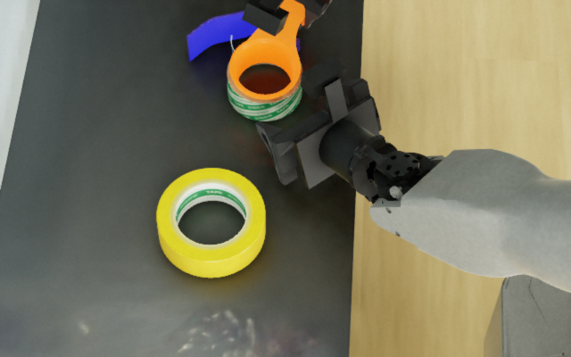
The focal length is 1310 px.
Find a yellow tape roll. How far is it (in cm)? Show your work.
Location: (217, 262)
Endpoints: (211, 167), (211, 277)
Span in pixels = 277 - 167 = 110 px
True span ≈ 12.3 cm
Depth = focal length · true span / span in pixels = 1310 · 12.3 / 110 = 146.5 cm
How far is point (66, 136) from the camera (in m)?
1.506
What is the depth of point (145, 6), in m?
1.607
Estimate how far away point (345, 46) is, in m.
1.578
